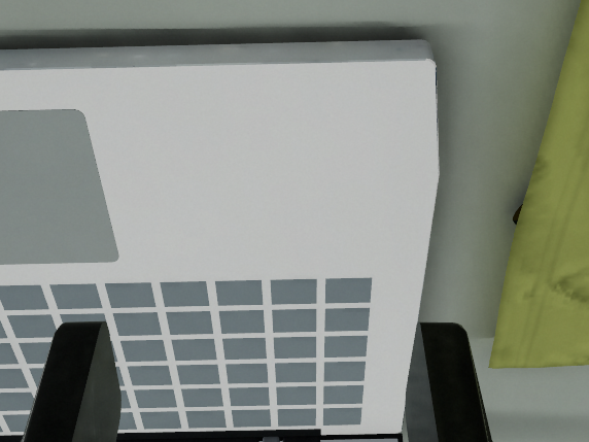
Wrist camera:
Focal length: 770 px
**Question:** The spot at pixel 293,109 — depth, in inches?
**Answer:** 11.0

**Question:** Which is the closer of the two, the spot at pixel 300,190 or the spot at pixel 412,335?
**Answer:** spot at pixel 300,190

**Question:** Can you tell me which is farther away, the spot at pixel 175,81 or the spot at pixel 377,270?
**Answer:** spot at pixel 377,270

